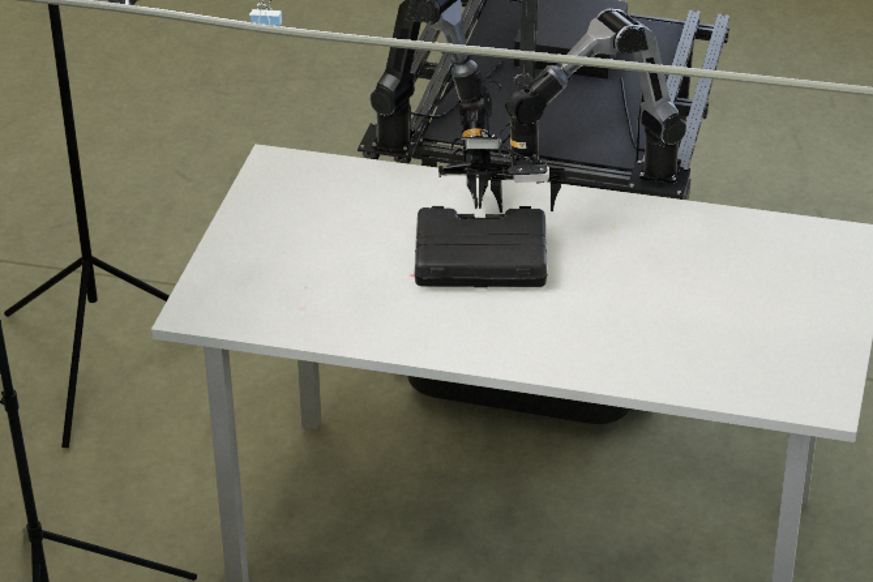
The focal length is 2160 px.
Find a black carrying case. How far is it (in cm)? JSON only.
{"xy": [491, 240], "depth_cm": 443.8}
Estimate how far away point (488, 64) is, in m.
5.155
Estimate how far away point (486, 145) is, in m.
4.517
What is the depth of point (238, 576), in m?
4.716
